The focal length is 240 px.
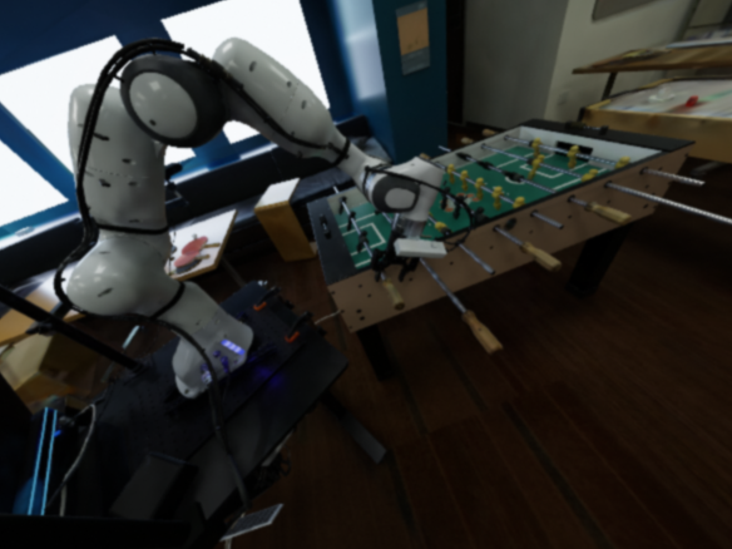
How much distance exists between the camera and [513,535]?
0.89m

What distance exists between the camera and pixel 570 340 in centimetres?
133.0

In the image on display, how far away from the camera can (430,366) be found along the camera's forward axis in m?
1.40

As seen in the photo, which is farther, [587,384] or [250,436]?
[587,384]

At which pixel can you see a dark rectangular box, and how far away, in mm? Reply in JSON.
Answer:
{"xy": [157, 478], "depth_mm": 464}

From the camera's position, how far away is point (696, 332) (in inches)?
48.18

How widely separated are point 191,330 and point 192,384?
158mm

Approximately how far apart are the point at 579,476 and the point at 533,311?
2.626ft

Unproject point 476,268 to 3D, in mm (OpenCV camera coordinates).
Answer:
(443, -21, 995)

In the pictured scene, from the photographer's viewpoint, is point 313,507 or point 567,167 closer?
point 313,507

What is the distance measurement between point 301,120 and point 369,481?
4.524 feet

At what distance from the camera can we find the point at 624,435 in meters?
1.01

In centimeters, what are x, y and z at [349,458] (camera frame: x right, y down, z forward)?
(-9.1, 89.2, 116.9)

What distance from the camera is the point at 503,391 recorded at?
48.29 inches

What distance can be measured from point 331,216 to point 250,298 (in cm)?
54.0

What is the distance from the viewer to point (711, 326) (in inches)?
48.38

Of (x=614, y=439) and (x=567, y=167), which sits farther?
(x=567, y=167)

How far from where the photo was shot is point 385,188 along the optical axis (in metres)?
0.52
